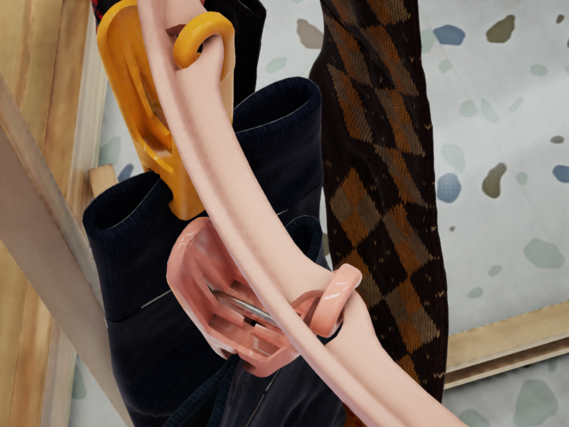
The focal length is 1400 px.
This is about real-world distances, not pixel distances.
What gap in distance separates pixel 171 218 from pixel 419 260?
17.3 cm

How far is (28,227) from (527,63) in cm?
42.0

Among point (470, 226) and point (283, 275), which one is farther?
point (470, 226)

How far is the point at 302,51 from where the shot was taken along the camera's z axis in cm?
69.1

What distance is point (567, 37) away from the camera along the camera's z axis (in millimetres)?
688

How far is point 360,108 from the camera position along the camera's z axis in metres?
0.487

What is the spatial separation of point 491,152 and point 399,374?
1.470ft

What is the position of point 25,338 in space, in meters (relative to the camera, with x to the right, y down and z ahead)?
(-0.108, 0.052, 0.583)

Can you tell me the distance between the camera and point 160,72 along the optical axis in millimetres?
260

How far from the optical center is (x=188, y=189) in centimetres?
31.8

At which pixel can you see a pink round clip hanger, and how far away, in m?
[231,197], 0.252 m

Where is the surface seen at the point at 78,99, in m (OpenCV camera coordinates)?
(-0.092, -0.051, 0.624)

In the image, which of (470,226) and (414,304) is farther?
(470,226)

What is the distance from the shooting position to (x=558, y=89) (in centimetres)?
67.8

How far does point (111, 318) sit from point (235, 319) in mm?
76

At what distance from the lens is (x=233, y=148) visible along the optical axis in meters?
0.256

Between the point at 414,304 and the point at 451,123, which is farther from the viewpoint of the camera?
the point at 451,123

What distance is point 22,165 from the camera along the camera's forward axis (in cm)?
28.1
